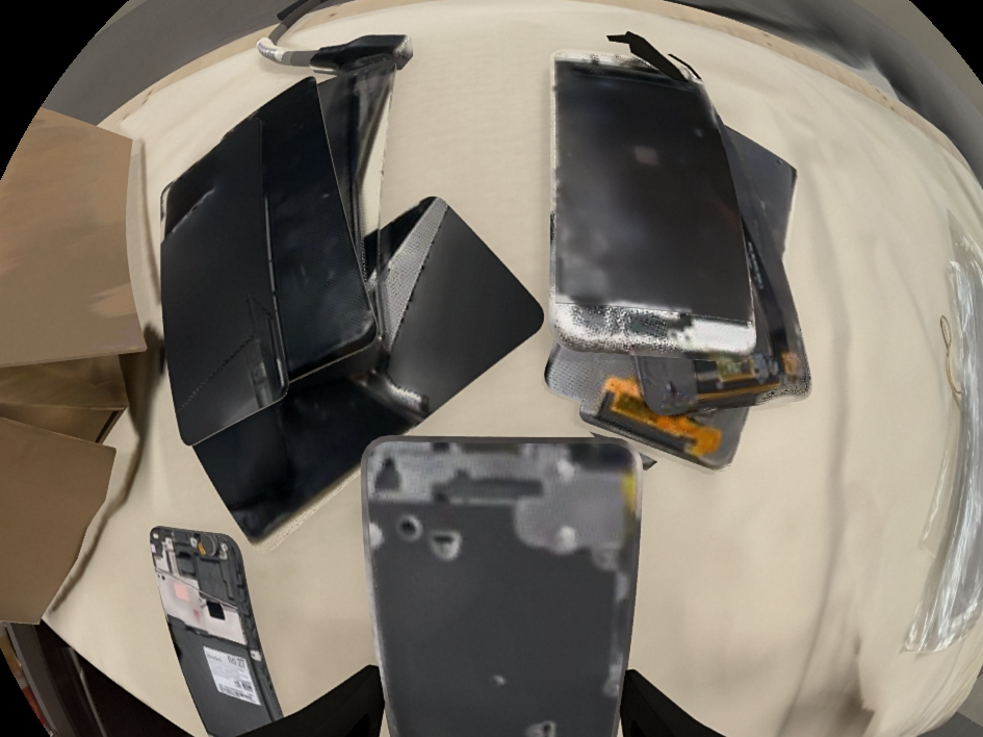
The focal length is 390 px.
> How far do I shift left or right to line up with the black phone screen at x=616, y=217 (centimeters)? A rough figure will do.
right by 4 centimeters
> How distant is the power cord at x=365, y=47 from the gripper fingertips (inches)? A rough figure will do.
11 inches
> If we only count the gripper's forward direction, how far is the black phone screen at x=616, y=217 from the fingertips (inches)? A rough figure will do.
2 inches
